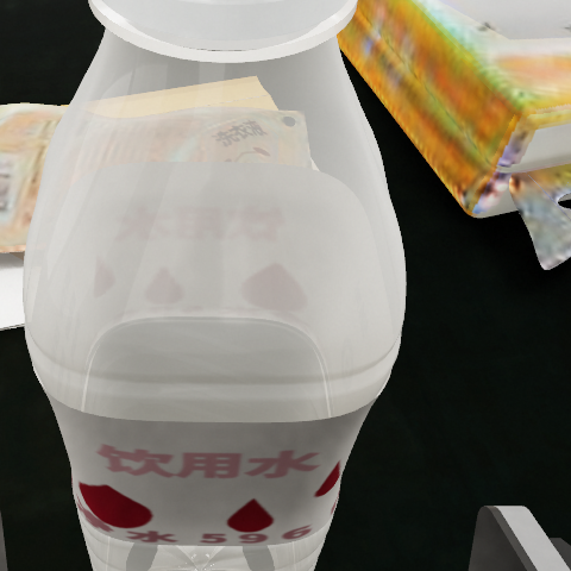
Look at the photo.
how far in front of the tool tip is point (557, 148), along the approach
[A] 22.6 centimeters
[B] 33.6 centimeters
[C] 15.3 centimeters
A

In the left-right direction, how far is point (557, 148) from the fingers?
[A] 16.3 centimeters to the right
[B] 16.3 centimeters to the left
A

